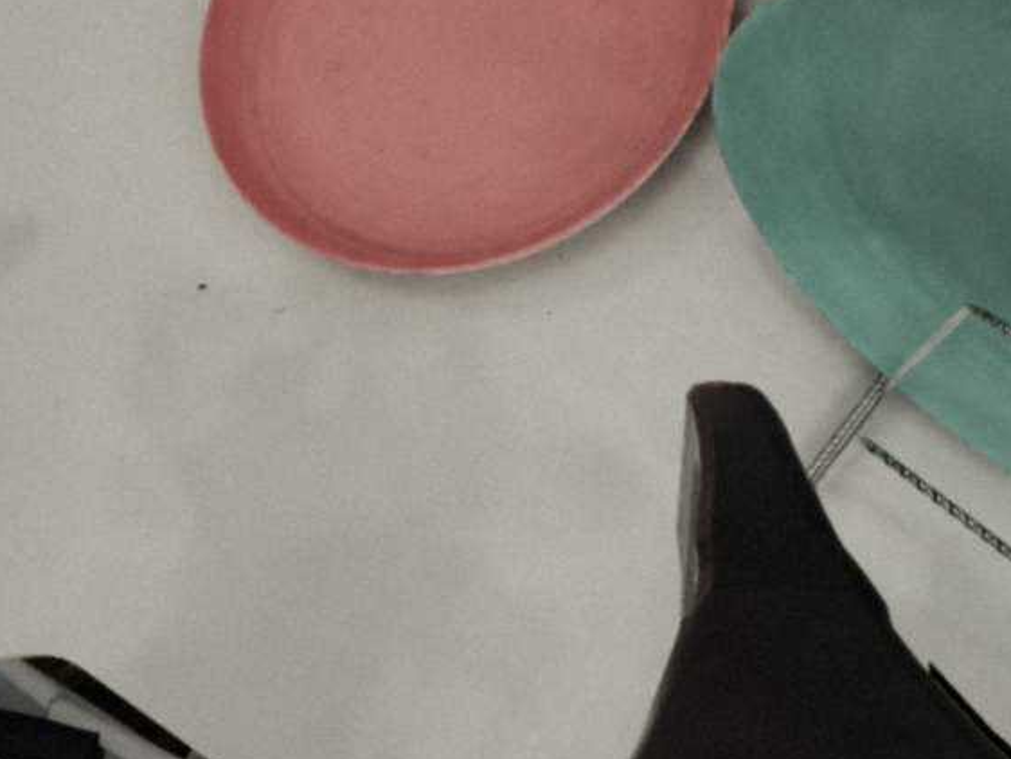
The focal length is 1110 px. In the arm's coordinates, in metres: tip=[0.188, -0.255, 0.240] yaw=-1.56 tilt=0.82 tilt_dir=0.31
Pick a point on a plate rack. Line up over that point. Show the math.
Plate rack: pixel (830, 457)
Where the gripper would land: (862, 583)
Error right in the image ≈ -0.003 m
Error up in the image ≈ 0.035 m
Image right, in the arm's axes = (cos(yaw), sin(yaw)) = (cos(-1.56), sin(-1.56)) = (0.011, -1.000)
Image up, in the arm's axes = (-sin(yaw), cos(yaw)) = (1.000, 0.011)
Move = error right × image right + error up × image up = -0.003 × (0.011, -1.000) + 0.035 × (1.000, 0.011) = (0.035, 0.003) m
Goal = tip + move = (0.188, -0.255) + (0.035, 0.003) = (0.223, -0.252) m
Distance to move = √(0.035² + 0.003²) = 0.035 m
Already lined up (within 0.02 m)? 0.035 ≥ 0.02, so no
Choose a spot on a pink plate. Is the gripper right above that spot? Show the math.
Pink plate: pixel (445, 101)
Where the gripper would land: (862, 583)
Error right in the image ≈ -0.117 m
Error up in the image ≈ 0.178 m
Image right, in the arm's axes = (cos(yaw), sin(yaw)) = (cos(-1.56), sin(-1.56)) = (0.011, -1.000)
Image up, in the arm's axes = (-sin(yaw), cos(yaw)) = (1.000, 0.011)
Move = error right × image right + error up × image up = -0.117 × (0.011, -1.000) + 0.178 × (1.000, 0.011) = (0.177, 0.119) m
Goal = tip + move = (0.188, -0.255) + (0.177, 0.119) = (0.365, -0.136) m
Distance to move = √(0.177² + 0.119²) = 0.213 m
Lined up (within 0.02 m)? 0.213 ≥ 0.02, so no
